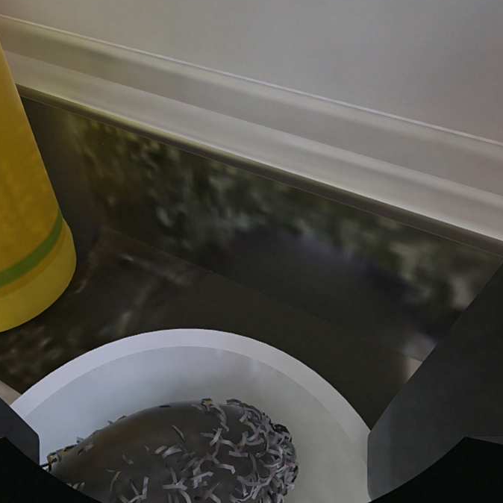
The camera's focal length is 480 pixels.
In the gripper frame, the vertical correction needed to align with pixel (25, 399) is 0.6 cm up.
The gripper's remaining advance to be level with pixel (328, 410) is 1.5 cm.
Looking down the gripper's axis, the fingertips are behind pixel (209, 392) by 3.5 cm.
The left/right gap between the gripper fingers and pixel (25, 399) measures 4.3 cm to the left.
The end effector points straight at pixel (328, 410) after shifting 2.8 cm to the right and 0.4 cm up.
